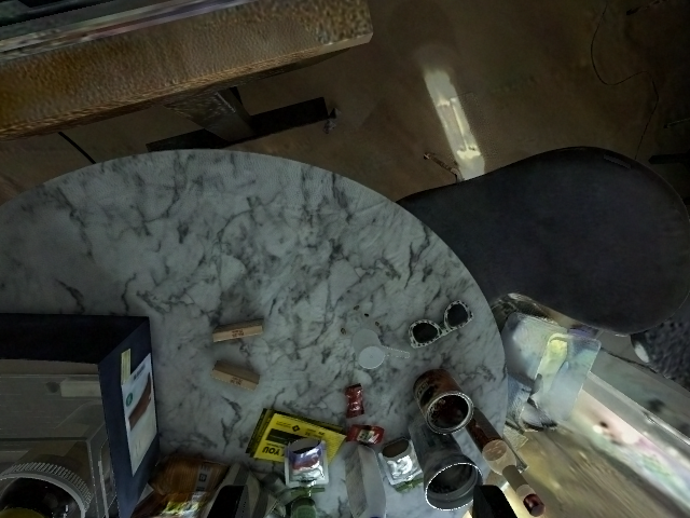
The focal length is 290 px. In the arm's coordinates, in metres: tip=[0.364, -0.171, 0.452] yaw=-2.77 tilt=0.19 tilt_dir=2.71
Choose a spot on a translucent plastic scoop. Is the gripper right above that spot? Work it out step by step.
Translucent plastic scoop: at (372, 345)
Going straight down, the gripper lands at: (316, 244)
Error right in the picture ≈ 0.082 m
Error up in the picture ≈ -0.153 m
Picture right, in the arm's axes = (cos(yaw), sin(yaw)) = (cos(-2.77), sin(-2.77)) = (-0.932, -0.363)
Picture up, in the arm's axes = (-sin(yaw), cos(yaw)) = (0.363, -0.932)
Move = error right * picture right + error up * picture up = 0.082 * (-0.932, -0.363) + (-0.153) * (0.363, -0.932) = (-0.132, 0.113) m
New position = tip + move = (0.364, -0.171) + (-0.132, 0.113) = (0.232, -0.058) m
Length of the move = sqrt((-0.132)^2 + 0.113^2) = 0.174 m
Lined up (within 0.02 m)? 0.174 >= 0.02, so no
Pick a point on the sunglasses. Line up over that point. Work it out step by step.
Sunglasses: at (419, 336)
Going straight down, the gripper lands at: (316, 244)
Error right in the picture ≈ 0.172 m
Error up in the picture ≈ -0.161 m
Picture right, in the arm's axes = (cos(yaw), sin(yaw)) = (cos(-2.77), sin(-2.77)) = (-0.932, -0.363)
Picture up, in the arm's axes = (-sin(yaw), cos(yaw)) = (0.363, -0.932)
Move = error right * picture right + error up * picture up = 0.172 * (-0.932, -0.363) + (-0.161) * (0.363, -0.932) = (-0.219, 0.088) m
New position = tip + move = (0.364, -0.171) + (-0.219, 0.088) = (0.145, -0.083) m
Length of the move = sqrt((-0.219)^2 + 0.088^2) = 0.236 m
Lined up already (within 0.02 m)? 0.236 >= 0.02, so no
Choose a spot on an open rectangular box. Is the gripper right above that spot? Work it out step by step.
Open rectangular box: at (126, 397)
Going straight down, the gripper lands at: (316, 244)
Error right in the picture ≈ -0.262 m
Error up in the picture ≈ -0.187 m
Picture right, in the arm's axes = (cos(yaw), sin(yaw)) = (cos(-2.77), sin(-2.77)) = (-0.932, -0.363)
Picture up, in the arm's axes = (-sin(yaw), cos(yaw)) = (0.363, -0.932)
Move = error right * picture right + error up * picture up = -0.262 * (-0.932, -0.363) + (-0.187) * (0.363, -0.932) = (0.176, 0.269) m
New position = tip + move = (0.364, -0.171) + (0.176, 0.269) = (0.540, 0.098) m
Length of the move = sqrt(0.176^2 + 0.269^2) = 0.321 m
Lined up (within 0.02 m)? 0.321 >= 0.02, so no
